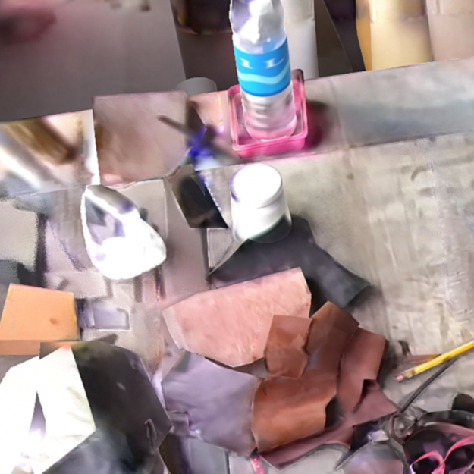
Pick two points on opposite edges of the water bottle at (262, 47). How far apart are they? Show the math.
True span ≈ 7.6 cm
Edge pixels: (234, 52), (288, 44)
Apparent span = √((288 − 234)² + (52 − 44)²) = 55 px
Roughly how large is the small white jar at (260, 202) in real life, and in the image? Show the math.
True span ≈ 10.8 cm
Edge pixels: (257, 163), (263, 242)
Apparent span = √((263 − 257)² + (242 − 163)²) = 79 px
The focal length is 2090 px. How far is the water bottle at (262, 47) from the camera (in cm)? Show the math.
Distance from the camera = focal length × true span / apparent span = 2090 × 7.6 / 55 = 288.8 cm
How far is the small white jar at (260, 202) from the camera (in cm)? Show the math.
Distance from the camera = focal length × true span / apparent span = 2090 × 10.8 / 79 = 285.7 cm
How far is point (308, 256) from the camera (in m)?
2.832
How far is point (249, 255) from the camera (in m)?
2.831
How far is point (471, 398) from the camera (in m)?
2.631
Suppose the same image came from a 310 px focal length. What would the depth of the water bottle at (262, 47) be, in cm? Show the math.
Distance from the camera = focal length × true span / apparent span = 310 × 7.6 / 55 = 42.8 cm
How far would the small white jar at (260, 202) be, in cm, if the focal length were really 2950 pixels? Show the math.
Distance from the camera = focal length × true span / apparent span = 2950 × 10.8 / 79 = 403.3 cm
